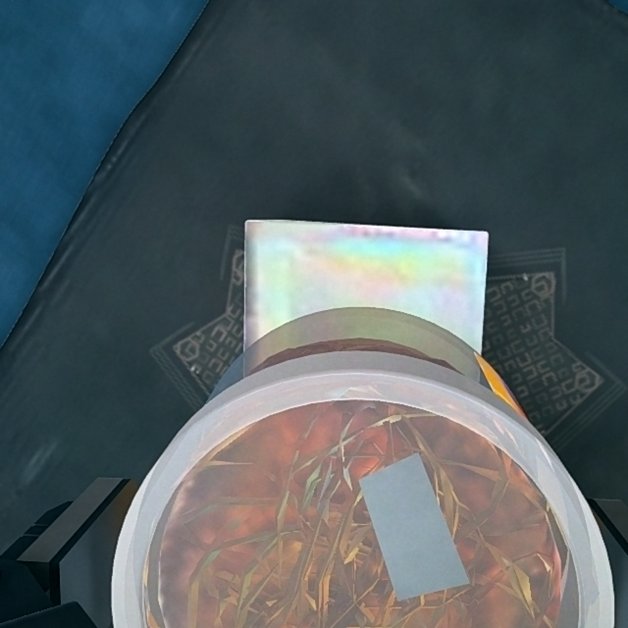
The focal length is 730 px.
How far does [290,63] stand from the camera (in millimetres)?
229

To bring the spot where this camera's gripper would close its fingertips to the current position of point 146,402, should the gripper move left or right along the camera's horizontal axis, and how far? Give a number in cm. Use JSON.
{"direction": "left", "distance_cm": 6.5}

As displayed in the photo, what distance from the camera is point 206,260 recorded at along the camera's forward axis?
0.788ft

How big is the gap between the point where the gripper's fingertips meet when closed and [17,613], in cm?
7.3

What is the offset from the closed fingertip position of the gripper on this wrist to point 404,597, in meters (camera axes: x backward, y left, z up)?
(0.030, -0.007, -0.004)

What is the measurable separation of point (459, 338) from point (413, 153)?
0.078 metres

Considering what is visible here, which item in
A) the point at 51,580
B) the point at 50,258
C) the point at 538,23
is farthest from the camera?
the point at 50,258

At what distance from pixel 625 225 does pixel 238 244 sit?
0.404ft

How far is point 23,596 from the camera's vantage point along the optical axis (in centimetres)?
9.6

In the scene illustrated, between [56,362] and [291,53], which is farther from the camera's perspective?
[56,362]

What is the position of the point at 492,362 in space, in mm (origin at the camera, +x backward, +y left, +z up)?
(-239, -58, -16)

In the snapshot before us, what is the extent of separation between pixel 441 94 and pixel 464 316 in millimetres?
86

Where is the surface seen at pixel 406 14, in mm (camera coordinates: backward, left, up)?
(-225, -29, 92)

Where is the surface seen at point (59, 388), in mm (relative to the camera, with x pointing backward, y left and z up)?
(-250, 87, -25)

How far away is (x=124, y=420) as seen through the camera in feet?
0.821

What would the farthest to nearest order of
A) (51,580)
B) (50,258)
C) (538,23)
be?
(50,258)
(538,23)
(51,580)

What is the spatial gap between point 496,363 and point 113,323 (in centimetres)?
12.8

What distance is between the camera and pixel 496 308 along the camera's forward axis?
23.6 cm

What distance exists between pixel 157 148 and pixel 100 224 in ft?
0.103

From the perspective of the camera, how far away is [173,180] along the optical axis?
0.237 metres

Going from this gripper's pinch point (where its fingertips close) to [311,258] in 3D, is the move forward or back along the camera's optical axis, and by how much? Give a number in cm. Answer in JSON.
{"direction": "forward", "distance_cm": 2.9}

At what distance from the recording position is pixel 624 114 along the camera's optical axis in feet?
0.737

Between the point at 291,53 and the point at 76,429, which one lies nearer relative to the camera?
the point at 291,53

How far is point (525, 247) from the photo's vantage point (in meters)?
0.233

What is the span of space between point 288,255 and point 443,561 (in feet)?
0.279

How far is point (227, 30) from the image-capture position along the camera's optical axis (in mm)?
229
